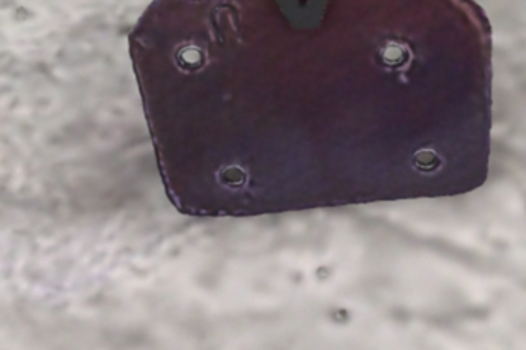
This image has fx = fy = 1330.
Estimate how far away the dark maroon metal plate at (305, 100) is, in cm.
78.1
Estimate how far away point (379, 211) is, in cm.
82.4
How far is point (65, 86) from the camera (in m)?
0.903
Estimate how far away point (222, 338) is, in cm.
78.1
